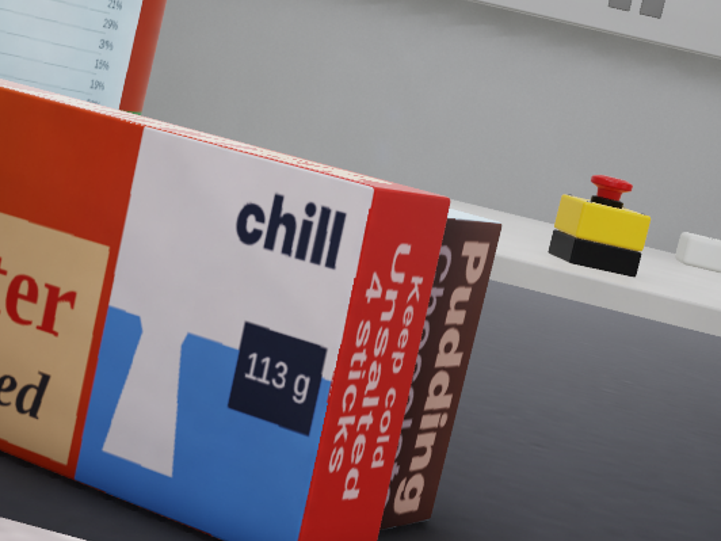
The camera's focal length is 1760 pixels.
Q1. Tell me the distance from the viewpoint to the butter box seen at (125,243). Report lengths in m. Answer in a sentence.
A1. The camera sees the butter box seen at (125,243) at a depth of 0.255 m.

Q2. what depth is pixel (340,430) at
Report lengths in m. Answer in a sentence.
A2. The camera is separated from pixel (340,430) by 0.242 m.

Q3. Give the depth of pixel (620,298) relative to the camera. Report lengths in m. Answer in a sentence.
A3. The scene depth at pixel (620,298) is 1.525 m.

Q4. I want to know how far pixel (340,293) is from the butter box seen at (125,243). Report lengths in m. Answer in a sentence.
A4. The distance separating pixel (340,293) and the butter box seen at (125,243) is roughly 0.037 m.

